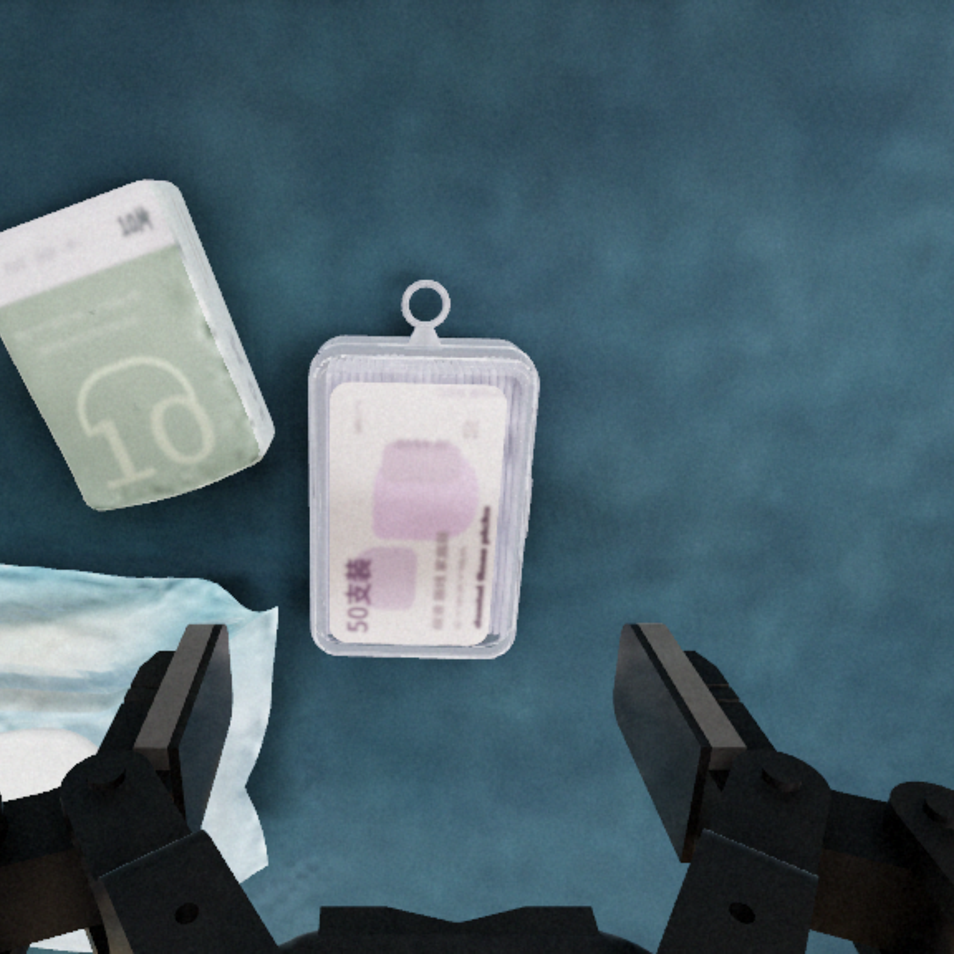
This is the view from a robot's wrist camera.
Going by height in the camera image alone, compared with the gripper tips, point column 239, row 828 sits lower.
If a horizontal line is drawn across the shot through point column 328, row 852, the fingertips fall above it.
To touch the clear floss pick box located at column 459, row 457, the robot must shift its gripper 0 inches to the right, 1 inch up and 2 inches forward.
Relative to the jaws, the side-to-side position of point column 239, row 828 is 2 inches to the left.
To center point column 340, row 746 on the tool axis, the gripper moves 1 inch to the left and 3 inches down.
